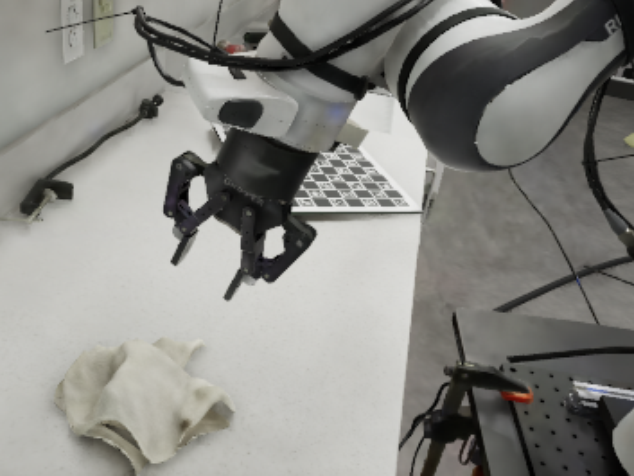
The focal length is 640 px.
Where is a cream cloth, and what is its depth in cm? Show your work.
Location: (151, 374)
Opposite edges: (73, 431), (188, 374)
Size in the image = sqrt((188 - 73)^2 + (431 - 374)^2) = 128 px
Actual size: about 13.2 cm
Distance from the camera = focal length * actual size / size in the image = 640 * 13.2 / 128 = 66.0 cm
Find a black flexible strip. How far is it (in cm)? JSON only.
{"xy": [33, 202], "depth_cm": 98.9}
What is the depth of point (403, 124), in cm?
147.0
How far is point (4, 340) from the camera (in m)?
0.75
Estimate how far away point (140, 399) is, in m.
0.65
